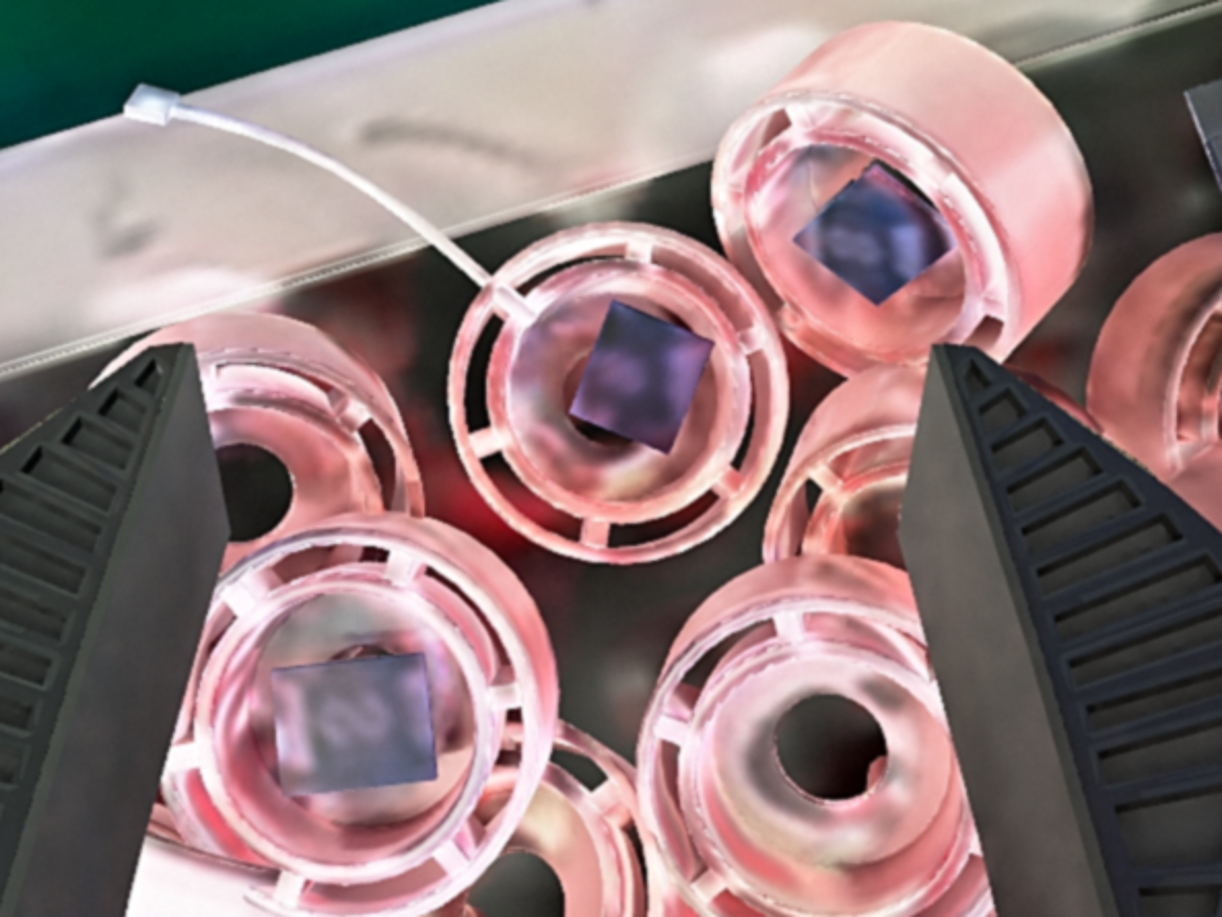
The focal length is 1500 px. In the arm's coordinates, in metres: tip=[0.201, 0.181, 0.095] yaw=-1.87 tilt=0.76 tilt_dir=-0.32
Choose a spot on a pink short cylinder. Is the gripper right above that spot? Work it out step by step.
Pink short cylinder: at (643, 384)
Where the gripper would land: (557, 413)
Offset right in the picture: about 0.014 m
Offset up in the picture: about 0.004 m
Picture right, in the arm's axes = (cos(yaw), sin(yaw)) = (cos(-1.87), sin(-1.87)) = (-0.295, -0.956)
Picture up, in the arm's axes = (-sin(yaw), cos(yaw)) = (0.956, -0.295)
Move = offset right * picture right + offset up * picture up = 0.014 * (-0.295, -0.956) + 0.004 * (0.956, -0.295) = (0.000, -0.015) m
New position = tip + move = (0.201, 0.181) + (0.000, -0.015) = (0.201, 0.166) m
Distance to move = sqrt(0.000^2 + (-0.015)^2) = 0.015 m
Lined up (within 0.02 m)? 0.015 < 0.02, so yes
